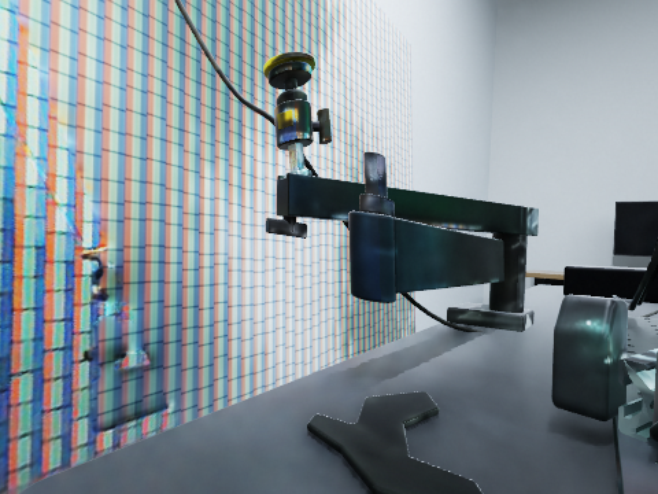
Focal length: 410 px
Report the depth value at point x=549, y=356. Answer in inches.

The camera is 11.5 inches from point x=549, y=356.

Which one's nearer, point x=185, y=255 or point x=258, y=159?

Point x=185, y=255, by the look of it.

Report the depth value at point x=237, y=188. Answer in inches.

Maybe 38.3 inches.

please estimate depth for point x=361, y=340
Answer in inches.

Somewhere near 57.0 inches.

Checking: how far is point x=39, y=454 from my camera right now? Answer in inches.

The camera is 24.6 inches from point x=39, y=454.

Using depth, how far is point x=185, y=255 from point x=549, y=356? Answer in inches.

It's about 28.1 inches.

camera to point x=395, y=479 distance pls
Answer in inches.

That's 4.7 inches.

